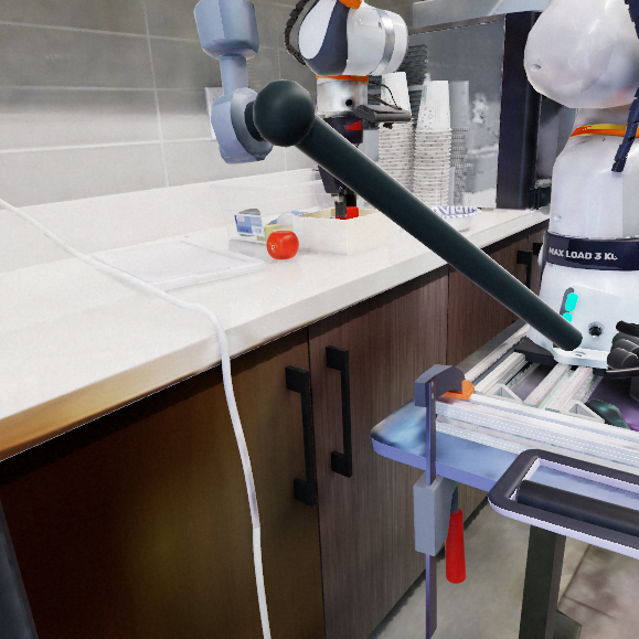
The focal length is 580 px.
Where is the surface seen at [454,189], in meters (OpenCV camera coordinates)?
(0.353, -0.341, 1.533)

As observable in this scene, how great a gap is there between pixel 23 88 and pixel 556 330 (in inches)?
39.65

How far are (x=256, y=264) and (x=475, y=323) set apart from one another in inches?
23.21

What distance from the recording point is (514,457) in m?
0.558

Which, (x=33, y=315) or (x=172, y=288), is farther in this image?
(x=172, y=288)

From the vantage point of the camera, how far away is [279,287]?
866 millimetres

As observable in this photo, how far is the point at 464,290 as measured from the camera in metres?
1.243

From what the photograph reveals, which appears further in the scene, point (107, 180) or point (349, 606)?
point (107, 180)

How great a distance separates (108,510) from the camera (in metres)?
0.620

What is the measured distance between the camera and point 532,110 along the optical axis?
1.369m

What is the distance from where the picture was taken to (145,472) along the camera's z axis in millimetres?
650

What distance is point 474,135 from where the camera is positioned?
146.3 centimetres

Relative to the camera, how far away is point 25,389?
55.5 centimetres

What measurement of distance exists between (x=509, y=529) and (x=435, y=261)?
36.40 inches

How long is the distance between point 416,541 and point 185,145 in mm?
1071

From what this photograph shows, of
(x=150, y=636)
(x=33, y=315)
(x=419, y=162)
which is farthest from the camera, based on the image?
(x=419, y=162)

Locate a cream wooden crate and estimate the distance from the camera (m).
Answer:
[341,237], 1.046 m

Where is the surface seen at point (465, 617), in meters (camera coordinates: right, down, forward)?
(0.336, 0.687, 1.326)
